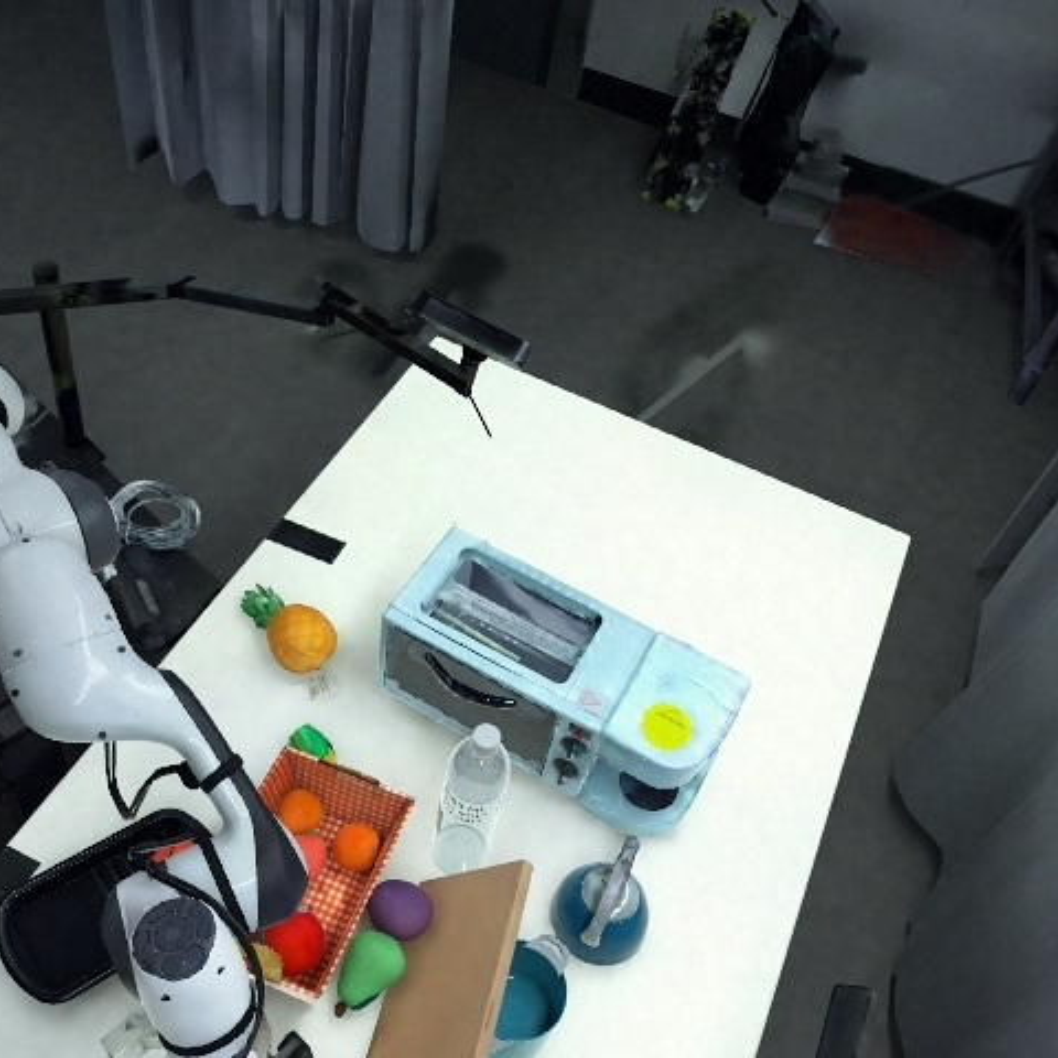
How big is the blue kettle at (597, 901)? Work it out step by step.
True size ≈ 12.4 cm
Edge pixels: (591, 862), (608, 965)
Size in pixels = √((608 - 591)² + (965 - 862)²) = 104 px
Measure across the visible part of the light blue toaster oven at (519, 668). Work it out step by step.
True size ≈ 44.5 cm
Edge pixels: (392, 603), (710, 766)
Size in pixels = √((710 - 392)² + (766 - 603)²) = 357 px
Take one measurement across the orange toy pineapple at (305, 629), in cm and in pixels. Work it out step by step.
True size ≈ 8.9 cm
Edge pixels: (273, 656), (324, 615)
Size in pixels = √((324 - 273)² + (656 - 615)²) = 65 px
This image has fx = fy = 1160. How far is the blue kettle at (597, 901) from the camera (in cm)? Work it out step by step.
Distance from the camera = focal length · true size / size in pixels = 1160 · 12.4 / 104 = 138.3 cm
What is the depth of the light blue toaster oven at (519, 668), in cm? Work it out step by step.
Distance from the camera = focal length · true size / size in pixels = 1160 · 44.5 / 357 = 144.6 cm
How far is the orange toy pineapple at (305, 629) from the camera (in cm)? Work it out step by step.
Distance from the camera = focal length · true size / size in pixels = 1160 · 8.9 / 65 = 158.8 cm
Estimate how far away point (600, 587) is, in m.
1.819
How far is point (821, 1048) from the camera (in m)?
1.014
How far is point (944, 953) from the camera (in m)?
2.033
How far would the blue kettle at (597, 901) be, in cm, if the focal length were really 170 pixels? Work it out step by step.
Distance from the camera = focal length · true size / size in pixels = 170 · 12.4 / 104 = 20.3 cm
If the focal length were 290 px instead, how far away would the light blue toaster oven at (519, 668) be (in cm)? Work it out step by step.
Distance from the camera = focal length · true size / size in pixels = 290 · 44.5 / 357 = 36.1 cm
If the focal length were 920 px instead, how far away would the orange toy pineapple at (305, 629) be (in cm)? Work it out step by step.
Distance from the camera = focal length · true size / size in pixels = 920 · 8.9 / 65 = 126.0 cm
